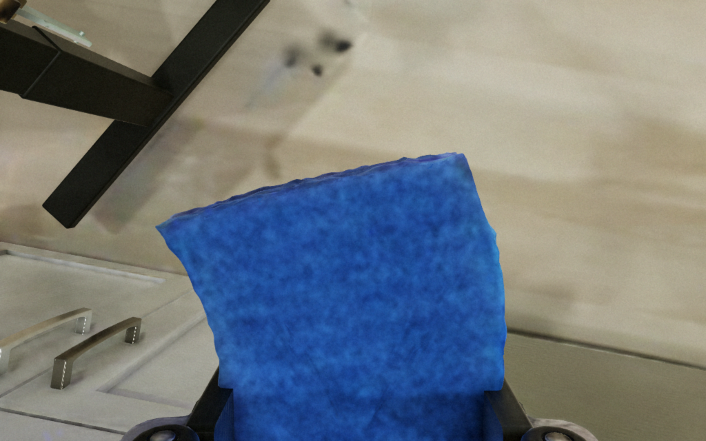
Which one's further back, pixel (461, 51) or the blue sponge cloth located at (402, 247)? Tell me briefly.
Pixel (461, 51) is further away.

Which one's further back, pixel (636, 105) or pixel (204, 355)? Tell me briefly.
Pixel (636, 105) is further away.

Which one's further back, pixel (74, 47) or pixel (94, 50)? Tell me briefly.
Pixel (94, 50) is further away.

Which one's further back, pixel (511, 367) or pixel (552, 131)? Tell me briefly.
Pixel (552, 131) is further away.

